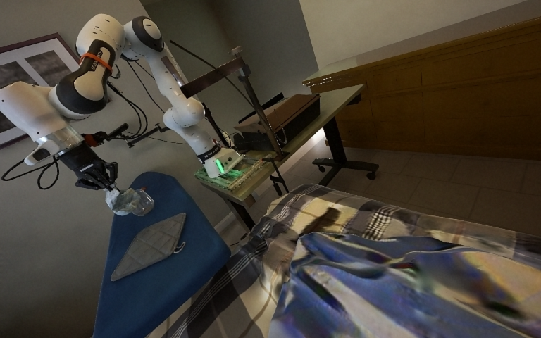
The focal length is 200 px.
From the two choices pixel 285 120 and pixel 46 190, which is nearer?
pixel 285 120

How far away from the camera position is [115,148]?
1.425 m

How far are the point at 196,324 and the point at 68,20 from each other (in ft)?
5.917

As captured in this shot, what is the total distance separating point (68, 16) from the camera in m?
1.199

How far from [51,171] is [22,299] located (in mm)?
839

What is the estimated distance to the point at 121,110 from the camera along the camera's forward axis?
1.416 m

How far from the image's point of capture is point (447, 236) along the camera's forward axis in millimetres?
458

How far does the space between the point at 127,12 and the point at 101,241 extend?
1633 mm

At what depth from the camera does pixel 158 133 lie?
5.173ft

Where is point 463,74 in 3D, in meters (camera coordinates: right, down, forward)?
(1.247, -0.606, 1.274)

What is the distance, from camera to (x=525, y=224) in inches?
40.57

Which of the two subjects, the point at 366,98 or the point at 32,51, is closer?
the point at 32,51

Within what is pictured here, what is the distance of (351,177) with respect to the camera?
187.4 cm

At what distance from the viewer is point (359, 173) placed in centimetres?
187.7

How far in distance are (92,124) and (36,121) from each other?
106.1 cm

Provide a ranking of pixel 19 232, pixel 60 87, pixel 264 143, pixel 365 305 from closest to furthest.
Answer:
pixel 365 305 < pixel 60 87 < pixel 264 143 < pixel 19 232

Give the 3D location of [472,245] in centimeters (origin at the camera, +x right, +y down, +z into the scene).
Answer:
(43.1, 16.3, 42.2)

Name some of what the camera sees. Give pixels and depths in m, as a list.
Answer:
- crumpled cloth (120, 202): 0.651 m
